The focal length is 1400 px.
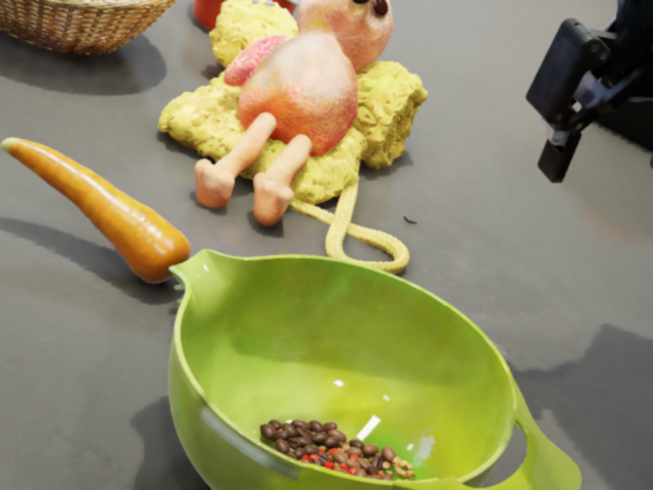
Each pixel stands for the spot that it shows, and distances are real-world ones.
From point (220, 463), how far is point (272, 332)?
0.148 m

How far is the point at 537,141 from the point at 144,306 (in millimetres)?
471

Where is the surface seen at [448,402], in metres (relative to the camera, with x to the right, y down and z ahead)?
(0.070, 0.091, 0.806)

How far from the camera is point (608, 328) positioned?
1.001 m

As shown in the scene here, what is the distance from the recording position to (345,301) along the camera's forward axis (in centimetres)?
82.6

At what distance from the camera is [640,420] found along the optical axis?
0.918 m

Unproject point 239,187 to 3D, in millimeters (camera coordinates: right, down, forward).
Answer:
(-64, -42, 1032)

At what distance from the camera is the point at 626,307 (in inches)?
40.59

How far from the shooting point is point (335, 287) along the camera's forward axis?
0.821 meters

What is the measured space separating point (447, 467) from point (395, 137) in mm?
372

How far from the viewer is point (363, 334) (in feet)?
2.727

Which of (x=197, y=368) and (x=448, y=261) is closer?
(x=197, y=368)

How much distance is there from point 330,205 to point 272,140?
2.54 inches

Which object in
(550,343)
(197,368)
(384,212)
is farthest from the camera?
(384,212)

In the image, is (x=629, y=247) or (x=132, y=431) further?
(x=629, y=247)

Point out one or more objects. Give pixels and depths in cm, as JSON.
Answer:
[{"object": "orange carrot", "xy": [133, 236], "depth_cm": 88.1}]

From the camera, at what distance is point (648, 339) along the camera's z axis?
1002mm

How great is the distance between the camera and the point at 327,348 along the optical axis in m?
0.833
